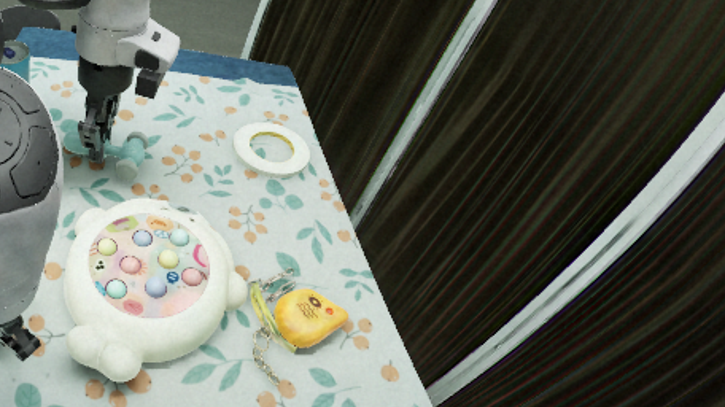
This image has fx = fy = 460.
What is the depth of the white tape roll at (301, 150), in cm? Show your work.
True size ~ 12.8 cm
Edge pixels: (233, 137), (306, 162)
Size in pixels = sqrt((306 - 233)**2 + (162 - 137)**2) = 77 px
Depth = focal length * true size / size in pixels = 460 * 12.8 / 77 = 76.5 cm
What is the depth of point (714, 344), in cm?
54.4
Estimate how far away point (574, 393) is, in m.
0.767
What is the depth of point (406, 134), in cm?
116.6
